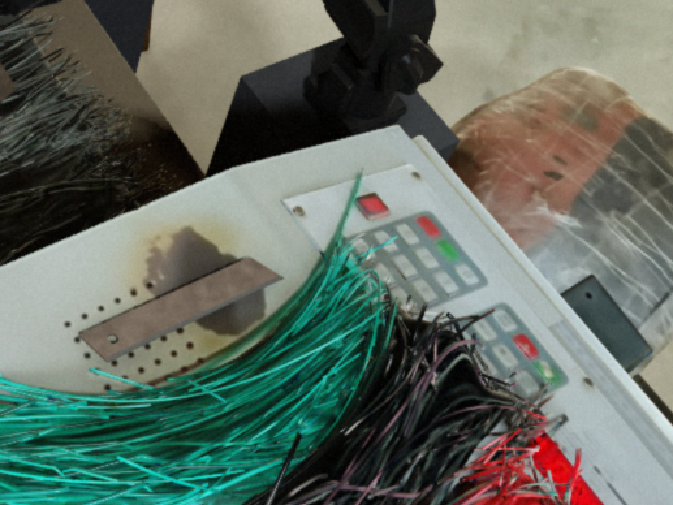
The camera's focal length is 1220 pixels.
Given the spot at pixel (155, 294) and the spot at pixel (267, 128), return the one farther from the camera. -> The spot at pixel (267, 128), by depth.
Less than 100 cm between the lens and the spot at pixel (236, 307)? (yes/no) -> yes
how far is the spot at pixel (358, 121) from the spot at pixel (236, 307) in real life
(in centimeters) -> Roughly 43.4 cm.
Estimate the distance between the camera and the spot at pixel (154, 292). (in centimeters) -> It's about 59.6 cm away.
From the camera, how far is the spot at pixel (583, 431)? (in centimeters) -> Depth: 65.2 cm.
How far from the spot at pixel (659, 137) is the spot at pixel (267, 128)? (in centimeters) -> That's roughly 48.0 cm.
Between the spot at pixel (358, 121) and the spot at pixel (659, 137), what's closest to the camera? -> The spot at pixel (358, 121) is nearer the lens.
